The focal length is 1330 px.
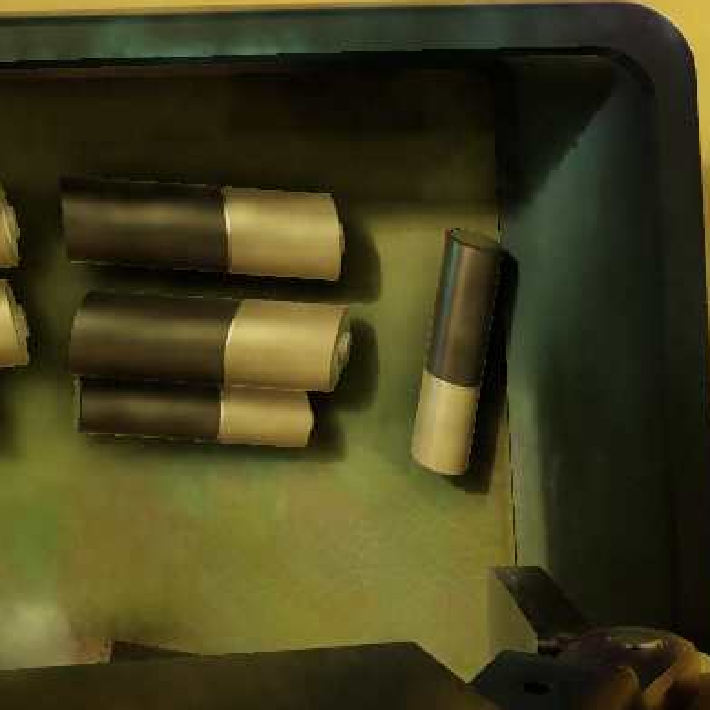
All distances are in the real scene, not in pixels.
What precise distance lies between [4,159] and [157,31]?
0.199ft

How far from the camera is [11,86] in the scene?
0.24 m

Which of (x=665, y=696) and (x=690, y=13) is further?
(x=690, y=13)

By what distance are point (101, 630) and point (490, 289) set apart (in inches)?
3.81

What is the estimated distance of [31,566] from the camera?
0.25 metres

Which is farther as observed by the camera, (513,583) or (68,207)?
(68,207)

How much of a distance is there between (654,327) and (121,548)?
0.356 ft

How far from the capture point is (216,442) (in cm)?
24.8

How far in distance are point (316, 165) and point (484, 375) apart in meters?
0.05

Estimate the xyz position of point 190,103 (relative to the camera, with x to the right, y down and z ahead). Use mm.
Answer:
(-30, -46, 241)

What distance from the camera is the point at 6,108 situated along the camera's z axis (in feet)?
0.79

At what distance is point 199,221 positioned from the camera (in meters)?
0.23

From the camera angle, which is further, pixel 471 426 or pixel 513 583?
pixel 471 426

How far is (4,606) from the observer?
25.0 centimetres

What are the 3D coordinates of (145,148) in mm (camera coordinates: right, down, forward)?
(-39, -38, 241)

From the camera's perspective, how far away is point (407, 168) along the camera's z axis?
0.24 meters

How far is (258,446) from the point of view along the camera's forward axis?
24.8cm
